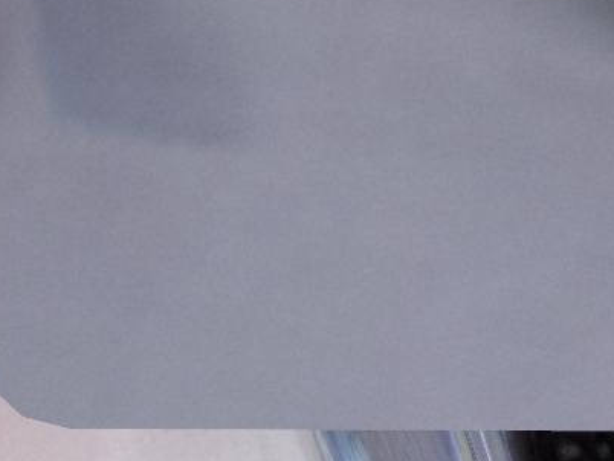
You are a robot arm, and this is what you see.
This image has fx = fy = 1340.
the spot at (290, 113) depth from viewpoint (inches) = 4.4
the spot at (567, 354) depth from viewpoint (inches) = 4.6
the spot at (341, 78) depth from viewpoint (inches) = 4.4
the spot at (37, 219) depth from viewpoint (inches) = 4.5
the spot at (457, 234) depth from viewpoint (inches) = 4.5
